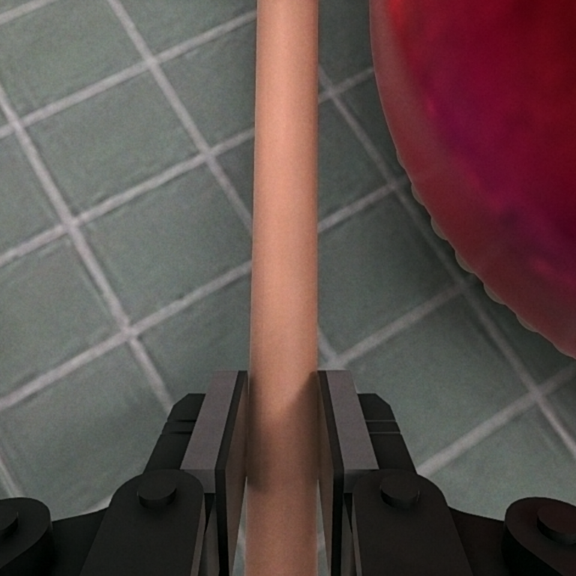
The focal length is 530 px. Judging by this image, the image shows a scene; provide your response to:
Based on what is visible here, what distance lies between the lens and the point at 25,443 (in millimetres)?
148

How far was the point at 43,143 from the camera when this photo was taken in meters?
0.170

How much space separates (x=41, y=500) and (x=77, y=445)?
0.017 m

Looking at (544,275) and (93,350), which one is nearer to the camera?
(544,275)

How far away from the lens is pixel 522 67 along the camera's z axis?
0.287 feet

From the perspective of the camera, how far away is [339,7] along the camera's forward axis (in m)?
0.188

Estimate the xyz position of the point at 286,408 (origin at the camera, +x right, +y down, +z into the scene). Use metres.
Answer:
(0.000, 0.024, 0.107)

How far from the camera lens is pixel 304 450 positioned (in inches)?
4.18

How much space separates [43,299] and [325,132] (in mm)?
104

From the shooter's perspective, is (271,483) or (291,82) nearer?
(271,483)

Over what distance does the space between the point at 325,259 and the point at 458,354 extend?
0.050m

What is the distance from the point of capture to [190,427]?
95mm

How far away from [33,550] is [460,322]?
13.3 centimetres

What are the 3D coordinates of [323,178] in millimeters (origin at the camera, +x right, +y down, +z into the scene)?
(12, -36, 173)

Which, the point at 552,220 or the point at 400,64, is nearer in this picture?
the point at 552,220

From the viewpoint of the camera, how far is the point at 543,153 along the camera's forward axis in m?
0.090

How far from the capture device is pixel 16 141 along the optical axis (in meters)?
0.169
